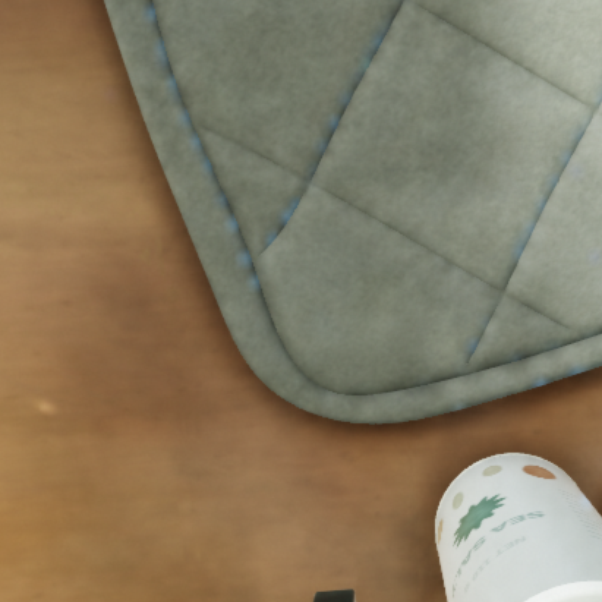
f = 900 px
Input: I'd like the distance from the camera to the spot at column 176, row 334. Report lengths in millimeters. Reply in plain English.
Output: About 237 millimetres from the camera.
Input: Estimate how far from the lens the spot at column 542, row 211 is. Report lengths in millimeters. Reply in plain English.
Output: I'd say 222 millimetres.
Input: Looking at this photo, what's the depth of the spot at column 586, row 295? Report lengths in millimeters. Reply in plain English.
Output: Roughly 221 millimetres from the viewpoint.
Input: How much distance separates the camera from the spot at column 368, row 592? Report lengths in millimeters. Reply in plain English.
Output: 238 millimetres from the camera.
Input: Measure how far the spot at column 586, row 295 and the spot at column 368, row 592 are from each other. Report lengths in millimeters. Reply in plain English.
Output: I'd say 97 millimetres.
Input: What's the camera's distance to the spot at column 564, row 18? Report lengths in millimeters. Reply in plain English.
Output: Close to 217 millimetres.
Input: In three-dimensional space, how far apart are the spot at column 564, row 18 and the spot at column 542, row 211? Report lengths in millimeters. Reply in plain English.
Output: It's about 48 millimetres.
